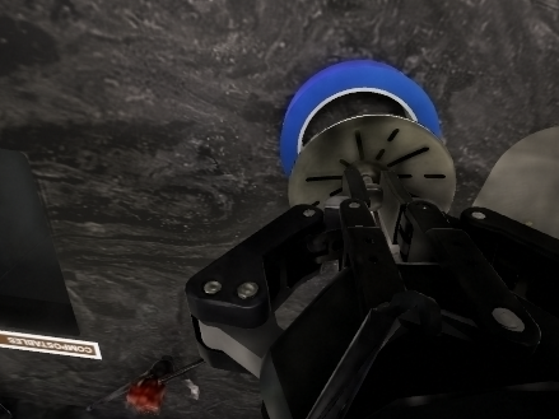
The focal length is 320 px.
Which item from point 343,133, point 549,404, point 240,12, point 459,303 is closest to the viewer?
point 549,404

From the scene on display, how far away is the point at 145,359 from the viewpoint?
0.418 m

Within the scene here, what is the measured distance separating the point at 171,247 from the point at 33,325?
0.778 ft

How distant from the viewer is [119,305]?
360mm

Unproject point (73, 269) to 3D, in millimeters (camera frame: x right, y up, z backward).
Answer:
(-205, -57, -332)

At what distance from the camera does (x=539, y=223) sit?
0.432m

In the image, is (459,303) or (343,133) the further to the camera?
(343,133)

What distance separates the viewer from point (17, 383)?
47.6 cm

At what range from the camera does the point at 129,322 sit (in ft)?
1.236

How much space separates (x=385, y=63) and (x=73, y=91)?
21.7 cm

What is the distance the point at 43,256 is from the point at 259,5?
0.660m

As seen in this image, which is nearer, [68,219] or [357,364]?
[357,364]

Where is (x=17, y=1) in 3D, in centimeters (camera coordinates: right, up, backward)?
(-16.2, 13.0, -19.4)

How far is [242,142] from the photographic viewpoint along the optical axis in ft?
0.776

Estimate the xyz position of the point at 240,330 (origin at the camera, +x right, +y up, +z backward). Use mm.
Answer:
(-10, -31, -87)

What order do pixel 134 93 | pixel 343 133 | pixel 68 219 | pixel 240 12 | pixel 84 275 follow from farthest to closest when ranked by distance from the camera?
pixel 84 275, pixel 68 219, pixel 134 93, pixel 240 12, pixel 343 133

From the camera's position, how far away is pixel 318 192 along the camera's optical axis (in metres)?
0.176

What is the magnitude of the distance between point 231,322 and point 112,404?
526mm

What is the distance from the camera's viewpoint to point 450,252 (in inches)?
3.53

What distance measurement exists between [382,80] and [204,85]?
119 millimetres

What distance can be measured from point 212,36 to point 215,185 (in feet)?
0.366

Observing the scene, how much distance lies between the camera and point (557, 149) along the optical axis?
0.368m

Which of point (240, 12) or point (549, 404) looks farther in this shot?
point (240, 12)
